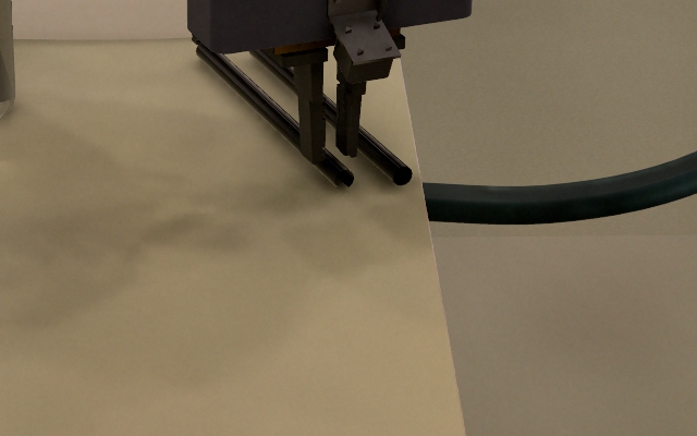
which one is more distant the black straw at column 246, row 84 or point column 657, row 409
Answer in JSON.
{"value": "point column 657, row 409"}
which one is more distant point column 15, row 158 or point column 676, row 209
Answer in JSON.
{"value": "point column 676, row 209"}
which one is more distant point column 56, row 432 or point column 642, row 350
Answer in JSON.
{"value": "point column 642, row 350"}
which one is more distant point column 493, row 255 or point column 9, row 262
Answer in JSON.
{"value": "point column 493, row 255"}
Determine the distance from point column 56, row 432 to the black straw at column 246, row 84. Answer in centimeters. Answer in JSON.
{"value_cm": 38}
